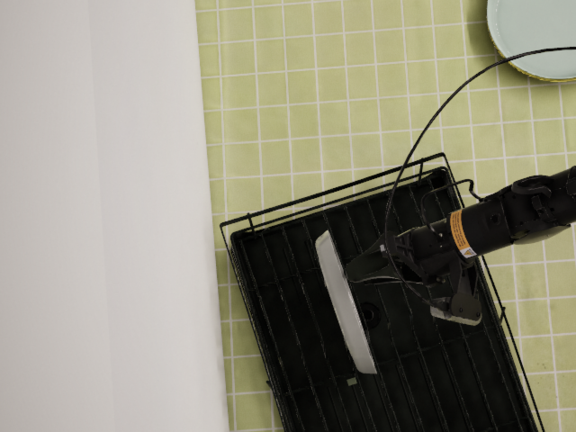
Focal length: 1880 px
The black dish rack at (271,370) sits 7.5 feet from the camera.
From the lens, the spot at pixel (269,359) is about 7.7 feet away.
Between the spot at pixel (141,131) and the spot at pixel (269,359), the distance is 2.0 feet.
